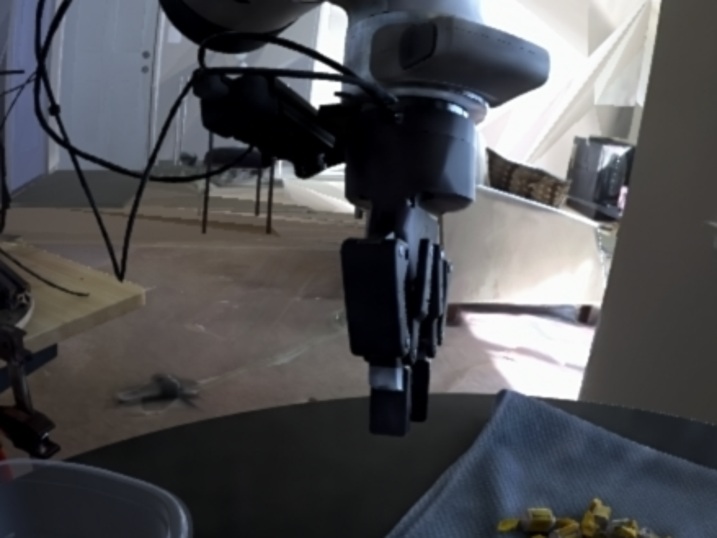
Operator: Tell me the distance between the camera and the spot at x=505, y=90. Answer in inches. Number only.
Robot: 11.5
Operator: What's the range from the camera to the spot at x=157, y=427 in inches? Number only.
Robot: 66.5
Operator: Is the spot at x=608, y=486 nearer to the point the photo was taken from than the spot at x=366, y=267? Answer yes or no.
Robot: no
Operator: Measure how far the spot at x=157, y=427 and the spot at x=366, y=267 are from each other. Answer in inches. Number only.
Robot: 63.6
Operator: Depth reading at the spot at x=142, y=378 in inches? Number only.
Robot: 76.7
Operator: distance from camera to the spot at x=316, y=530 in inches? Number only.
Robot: 14.8
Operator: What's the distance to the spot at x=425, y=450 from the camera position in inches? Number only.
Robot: 18.7
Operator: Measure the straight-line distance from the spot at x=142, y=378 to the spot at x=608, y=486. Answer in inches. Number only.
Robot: 71.1
